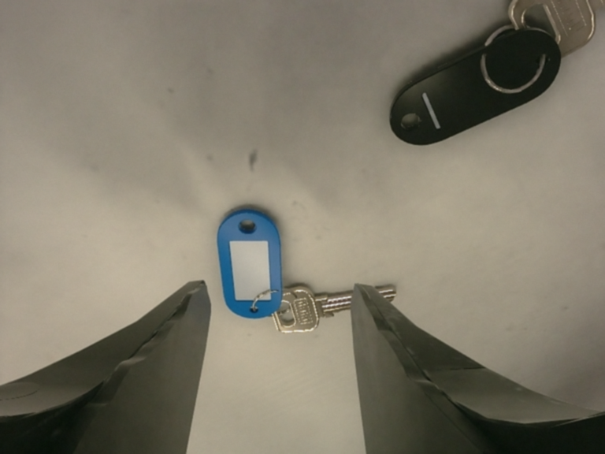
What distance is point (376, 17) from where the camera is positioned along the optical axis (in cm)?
13.3

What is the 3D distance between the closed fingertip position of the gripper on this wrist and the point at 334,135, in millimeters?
48

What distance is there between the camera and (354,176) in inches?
6.43

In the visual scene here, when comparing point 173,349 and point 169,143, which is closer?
point 173,349

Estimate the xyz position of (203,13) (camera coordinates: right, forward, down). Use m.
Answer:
(-0.026, 0.131, -0.057)

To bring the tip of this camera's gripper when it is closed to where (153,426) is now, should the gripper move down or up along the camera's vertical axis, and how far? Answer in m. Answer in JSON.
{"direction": "down", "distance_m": 0.024}

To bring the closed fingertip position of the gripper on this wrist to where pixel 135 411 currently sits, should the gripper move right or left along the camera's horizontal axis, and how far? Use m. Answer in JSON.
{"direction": "left", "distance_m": 0.021}

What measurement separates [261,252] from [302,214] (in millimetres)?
21

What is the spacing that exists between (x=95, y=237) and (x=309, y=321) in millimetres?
89

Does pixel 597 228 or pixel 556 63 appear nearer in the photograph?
pixel 556 63

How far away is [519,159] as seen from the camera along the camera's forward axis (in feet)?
0.530

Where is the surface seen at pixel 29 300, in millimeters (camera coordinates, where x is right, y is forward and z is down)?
(-107, 193, 29)

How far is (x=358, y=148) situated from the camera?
0.515 feet

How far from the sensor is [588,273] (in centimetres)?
19.4

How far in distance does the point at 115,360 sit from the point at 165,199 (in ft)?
0.289

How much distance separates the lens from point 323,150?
15.7cm

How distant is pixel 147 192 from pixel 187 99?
0.037 m

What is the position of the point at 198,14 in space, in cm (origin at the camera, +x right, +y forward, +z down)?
(-2.8, 13.1, -5.7)

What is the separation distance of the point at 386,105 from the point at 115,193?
9.3 cm

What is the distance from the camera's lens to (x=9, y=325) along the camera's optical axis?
0.201 m

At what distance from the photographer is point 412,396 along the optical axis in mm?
80

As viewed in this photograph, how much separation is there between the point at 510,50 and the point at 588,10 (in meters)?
0.022

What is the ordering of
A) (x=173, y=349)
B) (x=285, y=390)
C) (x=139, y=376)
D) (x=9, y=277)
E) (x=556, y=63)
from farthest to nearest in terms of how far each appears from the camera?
(x=285, y=390), (x=9, y=277), (x=556, y=63), (x=173, y=349), (x=139, y=376)

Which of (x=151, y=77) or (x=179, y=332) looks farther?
(x=151, y=77)

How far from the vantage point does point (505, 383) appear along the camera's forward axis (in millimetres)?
78

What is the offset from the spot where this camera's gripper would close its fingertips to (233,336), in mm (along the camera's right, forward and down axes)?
(-22, 69, 33)

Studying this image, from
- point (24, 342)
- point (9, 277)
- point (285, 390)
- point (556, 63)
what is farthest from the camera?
point (285, 390)
